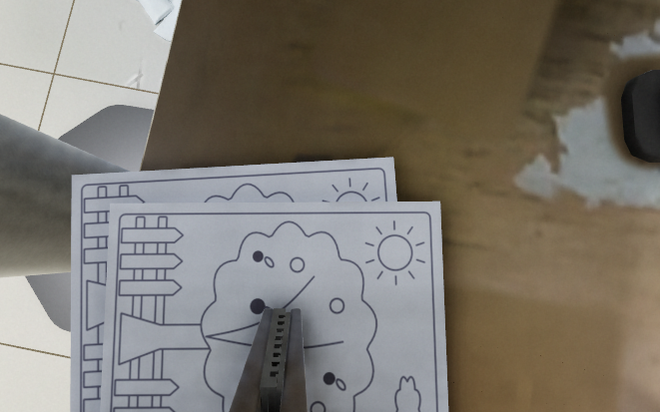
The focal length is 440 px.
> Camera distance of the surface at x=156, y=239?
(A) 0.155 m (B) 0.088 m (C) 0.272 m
A
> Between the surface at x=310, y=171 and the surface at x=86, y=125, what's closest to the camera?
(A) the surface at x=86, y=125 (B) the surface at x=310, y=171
B
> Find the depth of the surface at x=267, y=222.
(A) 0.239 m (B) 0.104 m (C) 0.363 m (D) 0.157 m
D
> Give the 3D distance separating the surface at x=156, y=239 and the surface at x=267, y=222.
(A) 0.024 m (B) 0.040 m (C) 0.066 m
B
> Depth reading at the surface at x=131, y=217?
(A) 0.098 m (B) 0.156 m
B
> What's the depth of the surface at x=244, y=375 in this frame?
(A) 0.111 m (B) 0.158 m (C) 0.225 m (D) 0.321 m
A
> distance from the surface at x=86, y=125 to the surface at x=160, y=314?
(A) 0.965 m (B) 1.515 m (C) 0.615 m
A
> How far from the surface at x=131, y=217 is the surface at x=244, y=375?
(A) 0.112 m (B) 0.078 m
B
